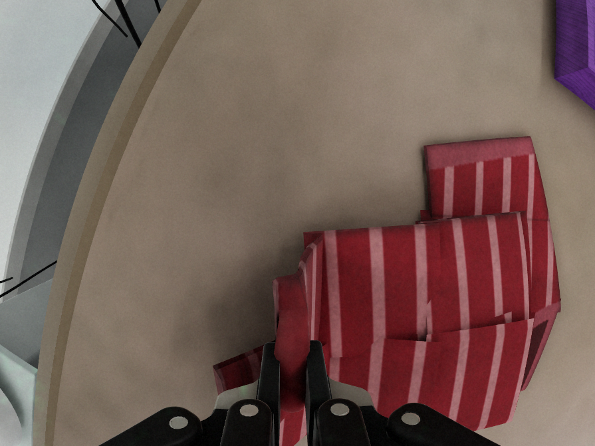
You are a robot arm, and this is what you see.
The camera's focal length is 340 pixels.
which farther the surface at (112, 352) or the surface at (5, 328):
surface at (5, 328)
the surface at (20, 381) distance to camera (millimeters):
316
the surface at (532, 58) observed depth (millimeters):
221
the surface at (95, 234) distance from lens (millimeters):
210
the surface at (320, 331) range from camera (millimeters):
198
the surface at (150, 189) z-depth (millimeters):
210
